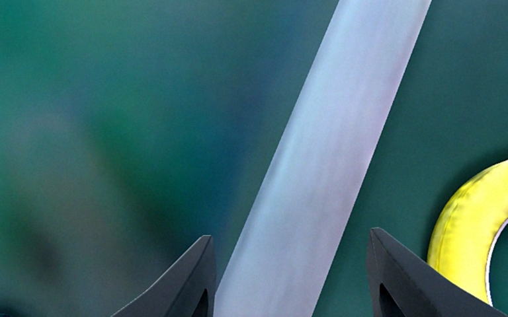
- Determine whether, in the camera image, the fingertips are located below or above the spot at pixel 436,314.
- above
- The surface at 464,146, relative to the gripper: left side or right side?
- right
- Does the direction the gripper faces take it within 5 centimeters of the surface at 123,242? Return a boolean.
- false
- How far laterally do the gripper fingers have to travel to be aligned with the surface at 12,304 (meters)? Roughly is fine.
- 0.11 meters to the left
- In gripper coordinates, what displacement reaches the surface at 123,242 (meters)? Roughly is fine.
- 0.07 meters to the left, then 0.04 meters down, then 0.04 meters forward
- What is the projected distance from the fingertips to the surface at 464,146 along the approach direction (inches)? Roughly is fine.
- 3 inches
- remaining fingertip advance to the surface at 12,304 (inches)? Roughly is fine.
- 1 inch
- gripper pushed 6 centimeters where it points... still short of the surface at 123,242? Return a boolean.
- false
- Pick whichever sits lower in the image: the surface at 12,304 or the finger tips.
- the surface at 12,304
